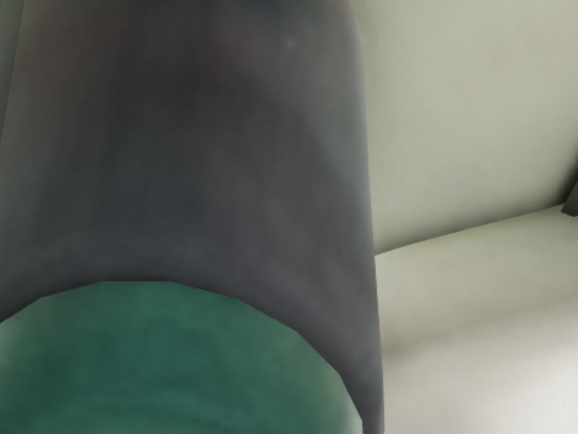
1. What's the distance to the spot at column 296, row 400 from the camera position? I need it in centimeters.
13 cm
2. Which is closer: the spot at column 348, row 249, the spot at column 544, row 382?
the spot at column 348, row 249
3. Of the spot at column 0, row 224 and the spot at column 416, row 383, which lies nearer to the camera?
the spot at column 0, row 224
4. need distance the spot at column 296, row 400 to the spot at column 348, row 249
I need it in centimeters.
3 cm
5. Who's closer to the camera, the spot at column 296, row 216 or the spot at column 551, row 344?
the spot at column 296, row 216
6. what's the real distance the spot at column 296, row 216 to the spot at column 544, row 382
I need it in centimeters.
9 cm
